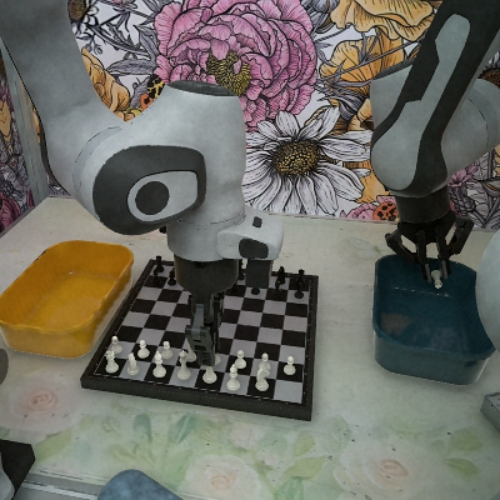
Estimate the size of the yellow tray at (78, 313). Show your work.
Actual size ≈ 25.3 cm
Edges: (16, 351), (122, 245)
Size in the image = √((122 − 16)² + (351 − 245)²) = 150 px
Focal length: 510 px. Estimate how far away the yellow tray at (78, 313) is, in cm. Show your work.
Depth = focal length × actual size / size in the image = 510 × 25.3 / 150 = 86.0 cm
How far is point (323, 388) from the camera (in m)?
0.70
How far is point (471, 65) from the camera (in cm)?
47.4
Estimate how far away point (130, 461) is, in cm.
60.2
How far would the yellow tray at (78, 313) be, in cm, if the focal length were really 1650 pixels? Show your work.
Depth = focal length × actual size / size in the image = 1650 × 25.3 / 150 = 278.3 cm
